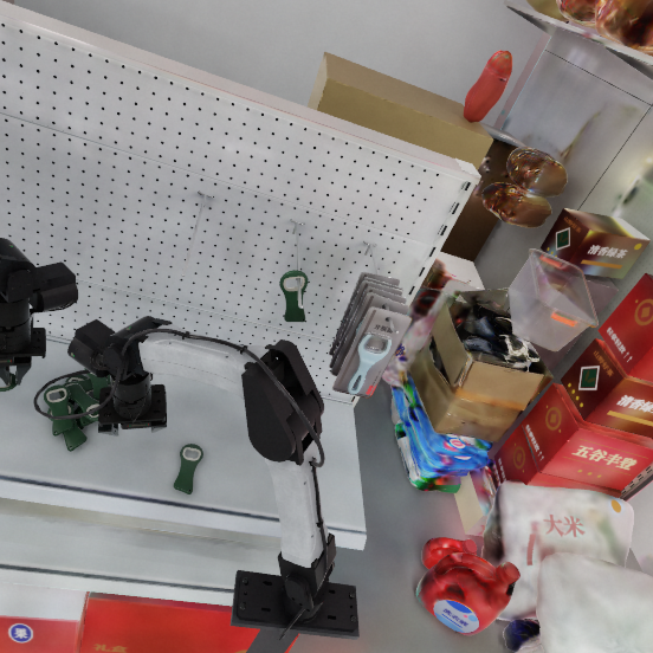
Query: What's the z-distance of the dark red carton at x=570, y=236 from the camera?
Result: around 2.10 m
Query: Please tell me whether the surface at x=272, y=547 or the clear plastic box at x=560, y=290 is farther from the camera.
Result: the clear plastic box at x=560, y=290
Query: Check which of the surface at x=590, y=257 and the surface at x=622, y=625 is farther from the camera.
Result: the surface at x=590, y=257
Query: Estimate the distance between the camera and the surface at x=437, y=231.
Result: around 0.97 m
